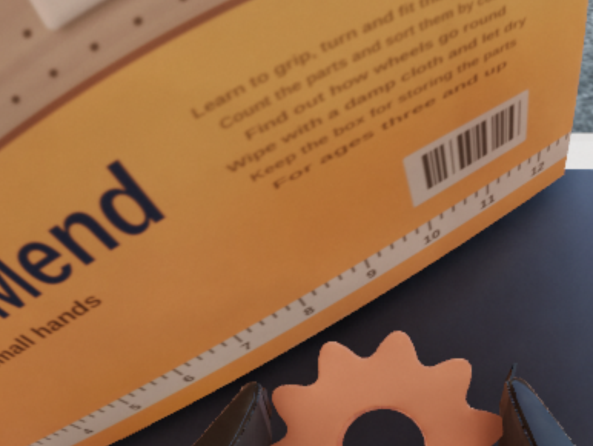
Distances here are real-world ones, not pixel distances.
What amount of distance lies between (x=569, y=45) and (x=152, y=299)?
17.2cm

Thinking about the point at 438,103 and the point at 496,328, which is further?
the point at 496,328

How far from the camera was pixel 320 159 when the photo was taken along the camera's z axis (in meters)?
0.14

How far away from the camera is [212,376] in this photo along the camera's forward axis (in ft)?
0.64

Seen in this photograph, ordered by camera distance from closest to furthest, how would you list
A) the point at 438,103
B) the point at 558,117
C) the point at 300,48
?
1. the point at 300,48
2. the point at 438,103
3. the point at 558,117

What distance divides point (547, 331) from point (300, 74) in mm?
146

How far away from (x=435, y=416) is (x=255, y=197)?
7.8cm

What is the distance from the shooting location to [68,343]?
0.485ft

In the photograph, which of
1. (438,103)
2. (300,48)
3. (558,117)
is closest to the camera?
(300,48)

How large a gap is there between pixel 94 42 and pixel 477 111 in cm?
12.1

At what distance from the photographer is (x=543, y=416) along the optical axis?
0.243ft

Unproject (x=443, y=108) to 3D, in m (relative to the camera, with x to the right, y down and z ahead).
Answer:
(0.047, -0.037, 0.141)

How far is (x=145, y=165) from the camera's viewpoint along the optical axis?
0.12 meters

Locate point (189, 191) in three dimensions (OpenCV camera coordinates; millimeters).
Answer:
(-29, -8, 127)

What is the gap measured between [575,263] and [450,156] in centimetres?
8.6

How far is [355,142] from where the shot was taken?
137 mm

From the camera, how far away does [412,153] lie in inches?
5.92

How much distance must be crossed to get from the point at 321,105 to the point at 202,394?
0.477ft

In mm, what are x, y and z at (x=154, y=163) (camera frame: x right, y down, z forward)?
(-37, -14, 116)

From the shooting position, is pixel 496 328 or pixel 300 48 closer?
pixel 300 48

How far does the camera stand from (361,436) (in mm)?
177

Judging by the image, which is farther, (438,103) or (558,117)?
(558,117)

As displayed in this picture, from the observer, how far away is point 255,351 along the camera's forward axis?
0.20m
